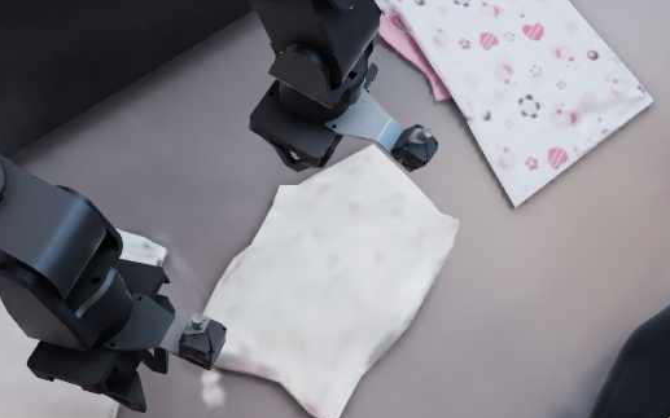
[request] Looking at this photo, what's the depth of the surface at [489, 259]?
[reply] Approximately 98.2 cm.
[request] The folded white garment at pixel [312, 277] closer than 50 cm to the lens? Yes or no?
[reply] No.
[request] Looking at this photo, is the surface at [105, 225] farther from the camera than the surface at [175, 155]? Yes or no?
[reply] No.
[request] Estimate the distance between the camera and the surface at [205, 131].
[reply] Approximately 104.1 cm.
